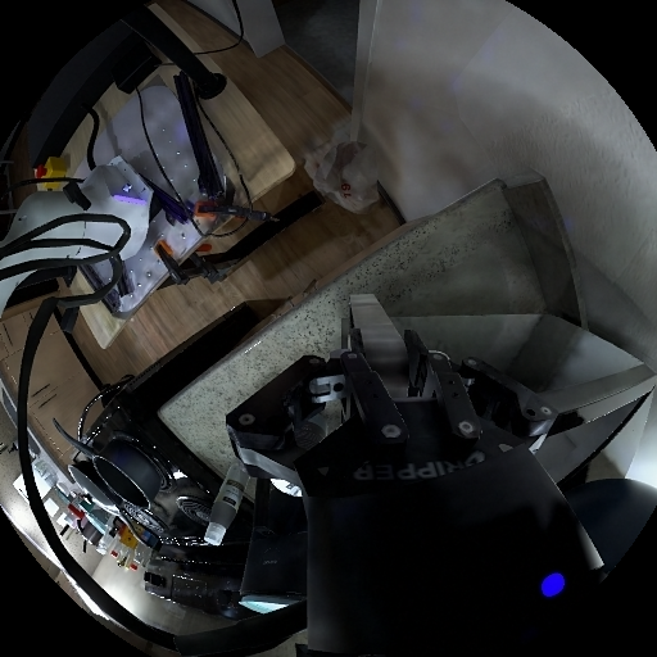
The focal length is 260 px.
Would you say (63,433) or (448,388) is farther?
(63,433)

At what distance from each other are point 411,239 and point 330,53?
1444mm

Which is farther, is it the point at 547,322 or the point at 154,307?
the point at 154,307

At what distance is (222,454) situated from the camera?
0.523 m

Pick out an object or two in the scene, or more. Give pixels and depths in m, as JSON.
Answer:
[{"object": "cooking pot", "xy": [125, 480], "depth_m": 0.482}, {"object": "plastic bag", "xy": [347, 176], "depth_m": 0.837}]

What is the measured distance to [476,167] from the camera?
0.356 m

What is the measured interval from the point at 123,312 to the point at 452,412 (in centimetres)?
66.5

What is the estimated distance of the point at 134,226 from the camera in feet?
1.084

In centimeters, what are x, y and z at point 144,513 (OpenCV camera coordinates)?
(-69.6, 70.1, 61.1)

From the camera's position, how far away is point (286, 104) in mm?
951

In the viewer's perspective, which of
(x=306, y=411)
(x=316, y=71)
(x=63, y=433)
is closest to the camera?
(x=306, y=411)

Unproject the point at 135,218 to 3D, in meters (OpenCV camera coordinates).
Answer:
(-0.332, -0.189, 0.326)

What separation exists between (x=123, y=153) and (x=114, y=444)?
0.690 m

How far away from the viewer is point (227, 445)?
0.510m

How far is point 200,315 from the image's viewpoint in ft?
4.388

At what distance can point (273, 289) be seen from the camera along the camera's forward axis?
4.178ft

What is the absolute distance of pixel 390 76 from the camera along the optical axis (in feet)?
1.103

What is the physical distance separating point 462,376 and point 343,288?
0.288m
